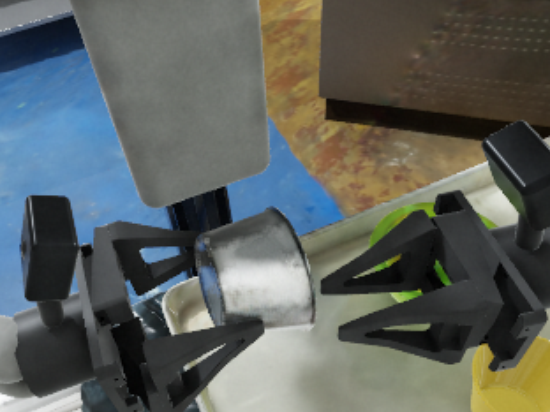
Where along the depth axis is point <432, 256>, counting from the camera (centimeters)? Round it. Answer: 35
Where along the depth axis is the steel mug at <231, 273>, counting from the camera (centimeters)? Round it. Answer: 30
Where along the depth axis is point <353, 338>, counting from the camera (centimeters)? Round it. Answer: 32
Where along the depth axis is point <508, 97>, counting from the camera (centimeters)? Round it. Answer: 176
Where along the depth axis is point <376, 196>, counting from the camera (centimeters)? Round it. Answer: 178
